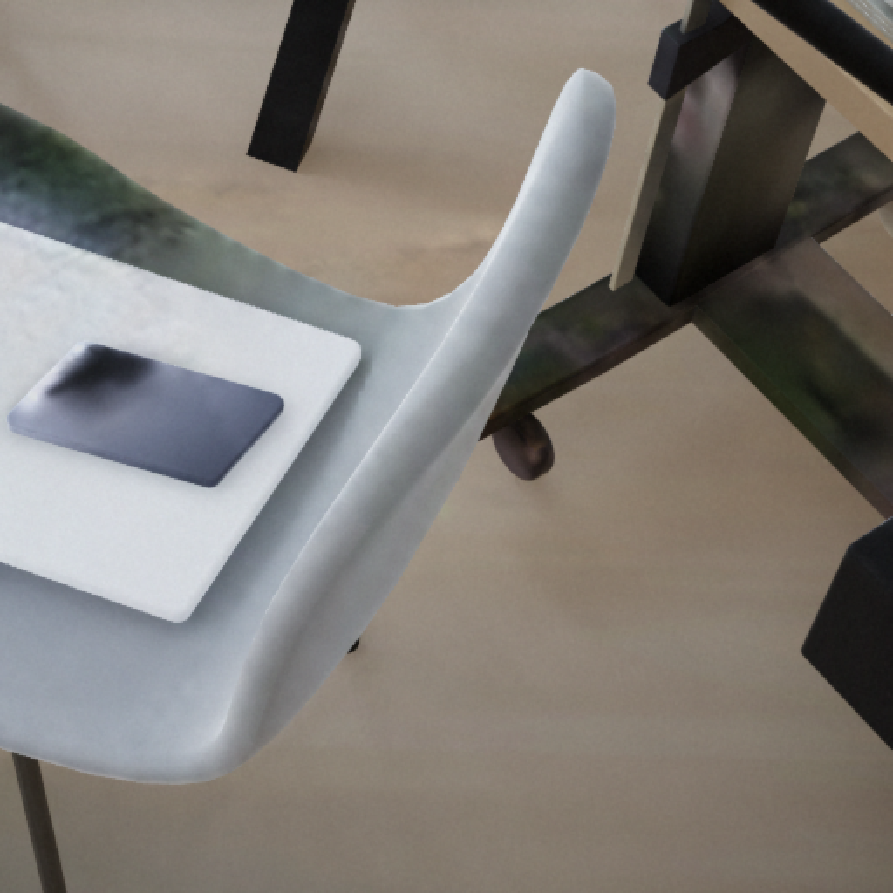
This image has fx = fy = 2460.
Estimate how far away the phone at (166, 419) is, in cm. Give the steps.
Real size ≈ 14.1 cm
Edge pixels: (38, 383), (254, 444)
Size in the image = √((254 − 38)² + (444 − 383)²) = 224 px
Distance from the camera = focal length × real size / size in the image = 2460 × 14.1 / 224 = 154.8 cm
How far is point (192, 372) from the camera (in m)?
1.562
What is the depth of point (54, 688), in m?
1.452
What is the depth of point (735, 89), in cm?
192.9
